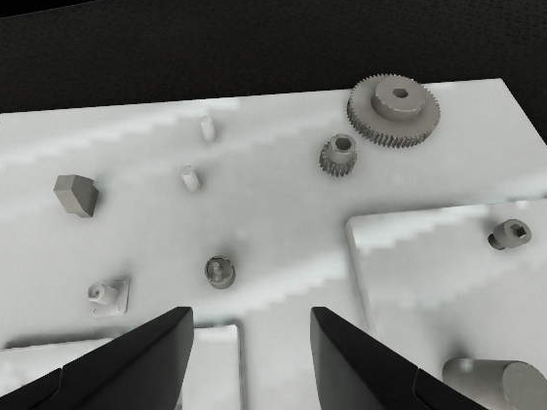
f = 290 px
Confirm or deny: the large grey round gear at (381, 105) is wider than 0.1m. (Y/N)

N

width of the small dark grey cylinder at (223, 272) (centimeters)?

1.4cm

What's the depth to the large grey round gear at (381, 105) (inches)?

7.6in

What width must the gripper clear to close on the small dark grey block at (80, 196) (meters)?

0.026m

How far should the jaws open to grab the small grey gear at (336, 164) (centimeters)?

2.2cm

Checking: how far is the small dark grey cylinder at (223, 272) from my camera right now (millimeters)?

147mm

